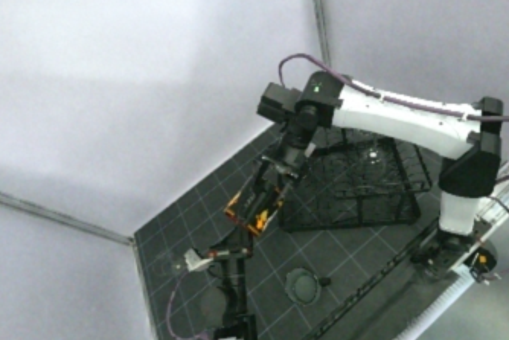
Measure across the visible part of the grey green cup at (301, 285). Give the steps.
Physical span ≈ 9.9 cm
Opposite edges: (285, 279), (319, 293)
Apparent span = √((319 − 285)² + (293 − 279)²) = 37 px
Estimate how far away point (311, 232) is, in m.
0.775
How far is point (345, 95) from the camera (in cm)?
34.9
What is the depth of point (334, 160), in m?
0.890
